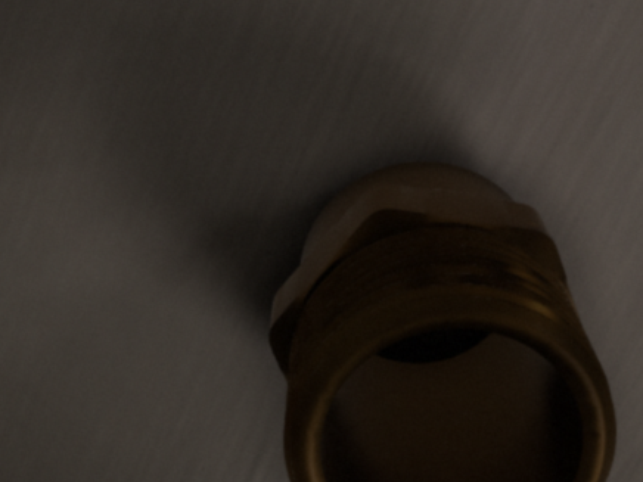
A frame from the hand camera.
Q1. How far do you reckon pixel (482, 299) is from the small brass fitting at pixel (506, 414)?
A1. 2.5 centimeters

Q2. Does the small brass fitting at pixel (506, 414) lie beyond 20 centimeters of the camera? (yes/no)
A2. no

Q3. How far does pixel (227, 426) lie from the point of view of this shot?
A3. 11.6 centimeters

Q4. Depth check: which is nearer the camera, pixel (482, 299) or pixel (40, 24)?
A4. pixel (482, 299)

